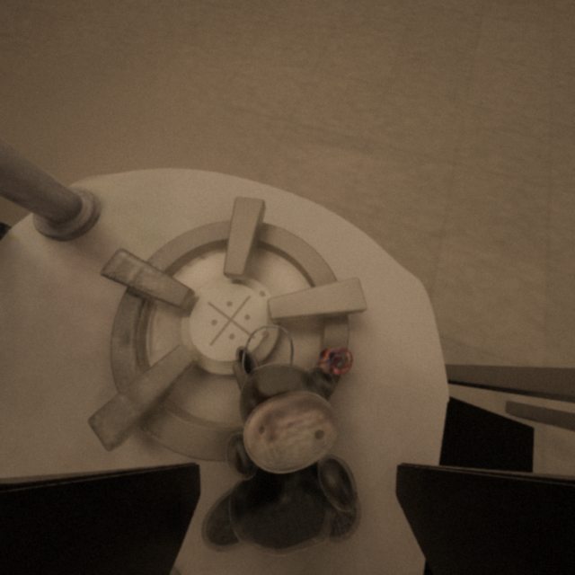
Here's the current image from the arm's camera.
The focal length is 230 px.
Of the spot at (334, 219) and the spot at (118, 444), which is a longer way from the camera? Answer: the spot at (334, 219)
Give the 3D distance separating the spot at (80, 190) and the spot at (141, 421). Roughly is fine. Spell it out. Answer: sixteen centimetres
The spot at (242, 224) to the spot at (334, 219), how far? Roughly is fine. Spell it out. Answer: seven centimetres
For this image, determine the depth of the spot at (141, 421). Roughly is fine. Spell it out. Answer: ten centimetres
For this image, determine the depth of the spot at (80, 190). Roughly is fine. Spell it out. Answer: sixteen centimetres
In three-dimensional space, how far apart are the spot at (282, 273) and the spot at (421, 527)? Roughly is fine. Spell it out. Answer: twelve centimetres
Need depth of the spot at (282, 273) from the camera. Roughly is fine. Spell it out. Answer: fourteen centimetres
